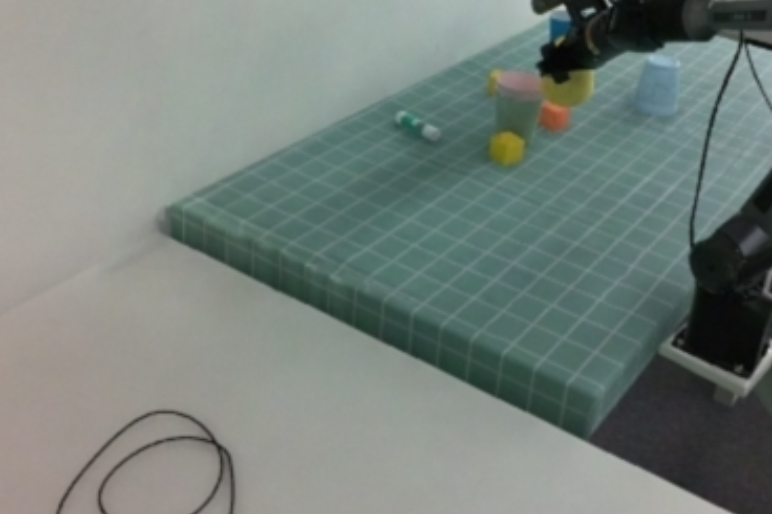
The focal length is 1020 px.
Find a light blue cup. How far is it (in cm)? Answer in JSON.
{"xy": [661, 68], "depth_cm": 167.4}
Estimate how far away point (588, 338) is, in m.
1.150
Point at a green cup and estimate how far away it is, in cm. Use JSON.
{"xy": [508, 114], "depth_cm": 151.9}
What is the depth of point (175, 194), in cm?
134.7
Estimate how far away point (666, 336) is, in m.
1.241
